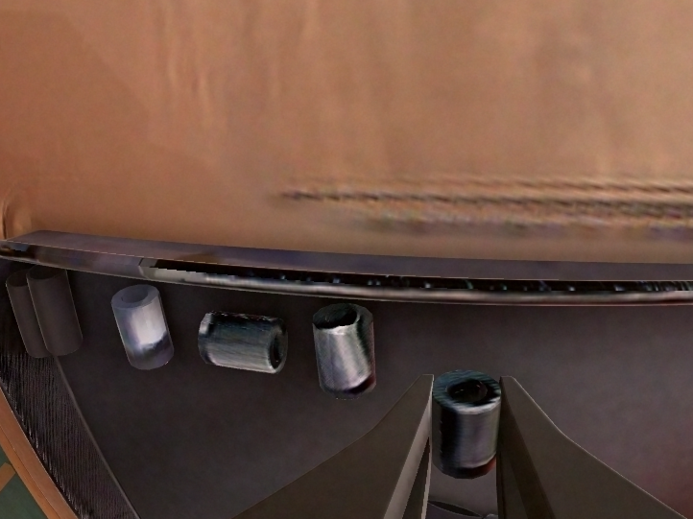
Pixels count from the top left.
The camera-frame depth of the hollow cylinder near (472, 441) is 4 inches.
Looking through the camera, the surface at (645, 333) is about 5 inches away.
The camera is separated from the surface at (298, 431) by 6 inches.
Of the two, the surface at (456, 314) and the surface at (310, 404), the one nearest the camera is the surface at (456, 314).
